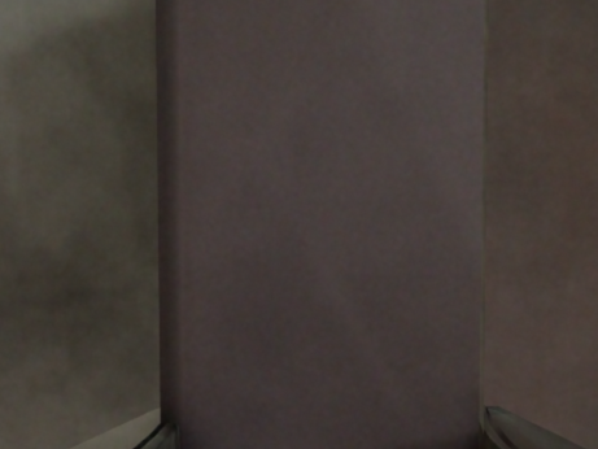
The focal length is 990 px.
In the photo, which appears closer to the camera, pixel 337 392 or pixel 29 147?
pixel 337 392

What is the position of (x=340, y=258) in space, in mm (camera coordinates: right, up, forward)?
(4, -3, 91)

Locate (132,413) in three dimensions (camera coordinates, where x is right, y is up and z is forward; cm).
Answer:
(-4.1, -4.7, 24.7)

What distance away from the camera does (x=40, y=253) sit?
0.196 meters

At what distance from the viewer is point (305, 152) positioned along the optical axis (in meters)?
0.091

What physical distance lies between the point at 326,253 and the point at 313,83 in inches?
0.62

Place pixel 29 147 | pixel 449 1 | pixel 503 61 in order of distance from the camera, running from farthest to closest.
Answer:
pixel 503 61 > pixel 29 147 > pixel 449 1

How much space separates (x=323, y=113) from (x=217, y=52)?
0.011m

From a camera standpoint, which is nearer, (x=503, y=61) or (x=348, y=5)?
(x=348, y=5)

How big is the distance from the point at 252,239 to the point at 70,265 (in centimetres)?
12.2

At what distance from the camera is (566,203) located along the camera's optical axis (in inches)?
26.49

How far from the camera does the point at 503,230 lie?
689 mm

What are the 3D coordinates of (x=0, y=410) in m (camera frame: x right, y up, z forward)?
(-0.058, -0.036, 0.197)

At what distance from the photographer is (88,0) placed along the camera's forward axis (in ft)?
0.668

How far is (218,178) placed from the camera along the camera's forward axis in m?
0.092

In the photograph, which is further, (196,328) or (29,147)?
(29,147)

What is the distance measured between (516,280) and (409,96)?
61.7cm

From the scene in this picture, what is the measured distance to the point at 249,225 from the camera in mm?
92

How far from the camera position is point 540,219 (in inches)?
26.76

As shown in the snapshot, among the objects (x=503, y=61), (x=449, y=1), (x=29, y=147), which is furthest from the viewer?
(x=503, y=61)

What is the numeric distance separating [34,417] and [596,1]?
1.798 feet

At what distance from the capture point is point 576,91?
66.5 centimetres
